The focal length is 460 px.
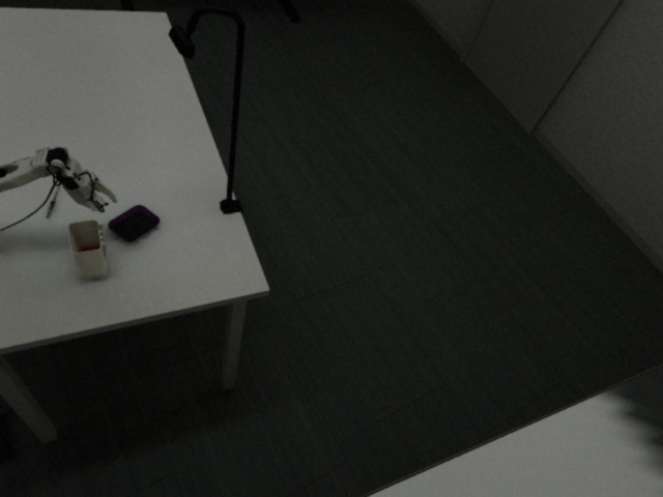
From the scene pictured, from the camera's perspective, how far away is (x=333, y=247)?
89.18 inches

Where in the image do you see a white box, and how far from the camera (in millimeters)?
(85, 237), 1093 millimeters

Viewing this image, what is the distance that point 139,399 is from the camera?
64.37 inches

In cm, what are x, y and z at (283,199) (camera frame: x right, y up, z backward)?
(-24.9, 25.5, -239.5)

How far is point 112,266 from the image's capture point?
1.124 meters

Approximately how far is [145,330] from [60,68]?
96.9 cm

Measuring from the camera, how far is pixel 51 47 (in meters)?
1.597

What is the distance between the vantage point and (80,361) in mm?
1670

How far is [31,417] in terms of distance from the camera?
1313 mm

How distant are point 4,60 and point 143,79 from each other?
423 mm

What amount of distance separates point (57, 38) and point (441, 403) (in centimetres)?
198.5

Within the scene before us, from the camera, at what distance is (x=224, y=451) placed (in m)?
1.589

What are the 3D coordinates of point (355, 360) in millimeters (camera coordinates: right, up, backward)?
(101, -465, -1914)

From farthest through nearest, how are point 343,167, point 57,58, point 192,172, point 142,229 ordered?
1. point 343,167
2. point 57,58
3. point 192,172
4. point 142,229

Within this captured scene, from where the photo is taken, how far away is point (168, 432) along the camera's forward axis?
5.214 feet

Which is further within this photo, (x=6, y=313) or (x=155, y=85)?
(x=155, y=85)

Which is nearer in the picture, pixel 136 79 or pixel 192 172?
pixel 192 172

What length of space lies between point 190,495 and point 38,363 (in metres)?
0.711
